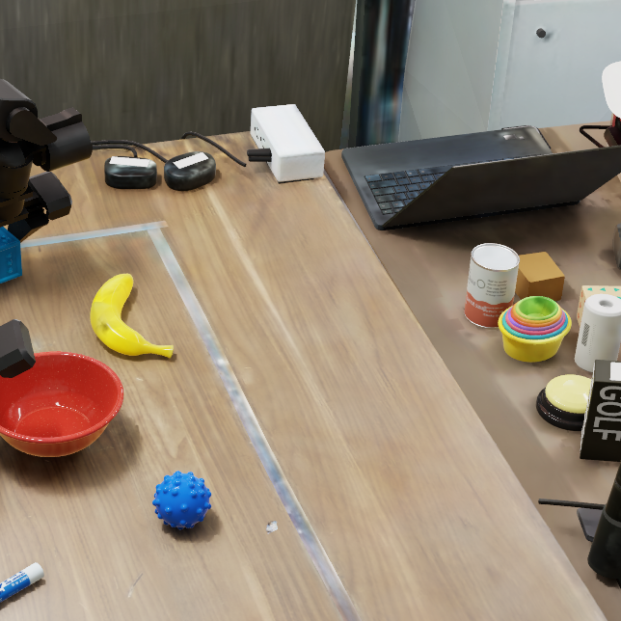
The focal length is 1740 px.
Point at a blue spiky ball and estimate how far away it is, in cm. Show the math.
Position in the image: (185, 497)
Opposite edges: (156, 485), (205, 514)
Size in pixels = sqrt((205 - 156)^2 + (514 - 485)^2) = 57 px
Real size ≈ 6.2 cm
Distance from the camera = focal length * real size / size in pixels = 1740 * 6.2 / 57 = 189.3 cm
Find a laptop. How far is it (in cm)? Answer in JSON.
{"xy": [525, 153], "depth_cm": 265.4}
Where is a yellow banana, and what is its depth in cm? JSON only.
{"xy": [119, 287], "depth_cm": 220.6}
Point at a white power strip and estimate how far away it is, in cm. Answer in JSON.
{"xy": [282, 125], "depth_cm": 251.9}
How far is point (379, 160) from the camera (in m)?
2.622
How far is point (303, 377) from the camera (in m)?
2.131
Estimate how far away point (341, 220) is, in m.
2.413
